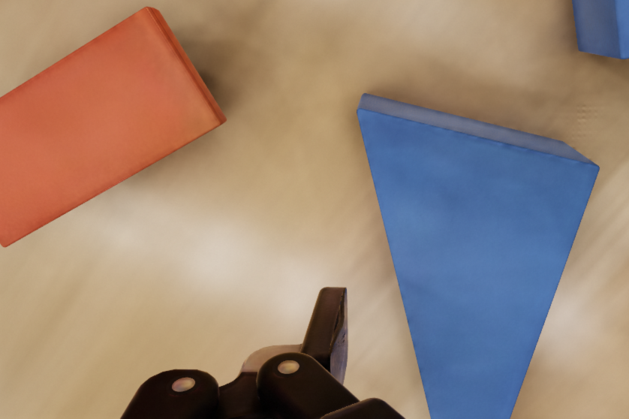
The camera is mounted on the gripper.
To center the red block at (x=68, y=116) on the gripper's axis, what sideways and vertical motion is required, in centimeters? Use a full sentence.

It's 11.8 cm to the left and 5.2 cm up in the gripper's frame.

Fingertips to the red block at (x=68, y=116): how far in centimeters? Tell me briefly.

Around 12.9 cm to the red block at (x=68, y=116).

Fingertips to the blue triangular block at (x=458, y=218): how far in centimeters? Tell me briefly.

Around 2.7 cm to the blue triangular block at (x=458, y=218).

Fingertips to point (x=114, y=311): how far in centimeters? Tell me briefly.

Around 14.9 cm to point (x=114, y=311).

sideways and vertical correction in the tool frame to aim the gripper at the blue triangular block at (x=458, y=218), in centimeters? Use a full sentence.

The gripper should go 0.7 cm to the left and 2.1 cm up.

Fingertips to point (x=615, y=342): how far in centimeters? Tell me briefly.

Around 9.3 cm to point (x=615, y=342).

